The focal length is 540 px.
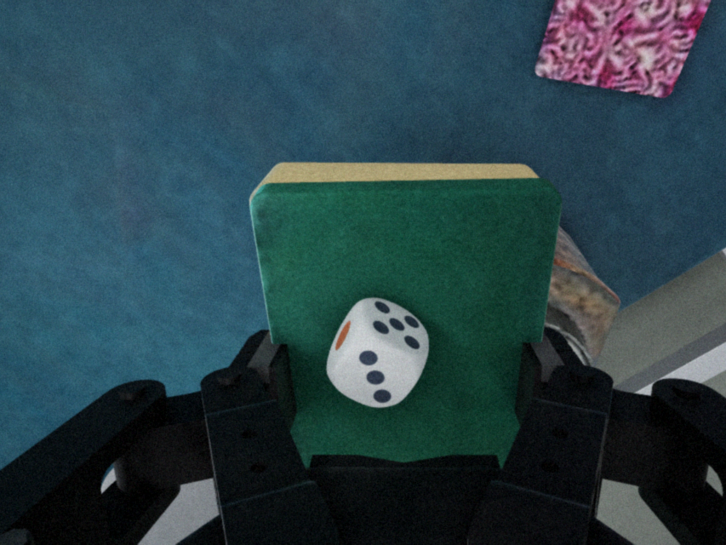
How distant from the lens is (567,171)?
235mm

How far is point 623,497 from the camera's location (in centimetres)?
140.2

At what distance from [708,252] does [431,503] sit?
9.31 inches

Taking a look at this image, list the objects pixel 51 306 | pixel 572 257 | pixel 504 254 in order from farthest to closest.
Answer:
pixel 51 306 → pixel 572 257 → pixel 504 254

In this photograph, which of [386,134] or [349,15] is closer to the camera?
[349,15]

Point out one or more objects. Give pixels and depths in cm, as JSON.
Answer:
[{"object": "white die", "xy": [385, 347], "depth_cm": 11.0}]

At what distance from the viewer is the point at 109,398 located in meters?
0.108

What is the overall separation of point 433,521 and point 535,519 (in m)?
0.017

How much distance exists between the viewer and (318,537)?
0.200 feet

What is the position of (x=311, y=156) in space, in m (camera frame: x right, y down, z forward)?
(-0.023, -0.052, 0.239)

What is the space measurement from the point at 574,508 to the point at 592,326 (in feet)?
0.487

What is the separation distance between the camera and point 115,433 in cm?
9.6

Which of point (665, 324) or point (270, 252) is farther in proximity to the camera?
point (665, 324)

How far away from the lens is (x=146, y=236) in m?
0.265

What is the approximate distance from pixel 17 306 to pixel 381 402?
0.255m

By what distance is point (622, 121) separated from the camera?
22.3 centimetres

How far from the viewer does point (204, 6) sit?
0.212 m

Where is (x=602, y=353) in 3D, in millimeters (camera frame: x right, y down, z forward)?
(531, 180, 1169)
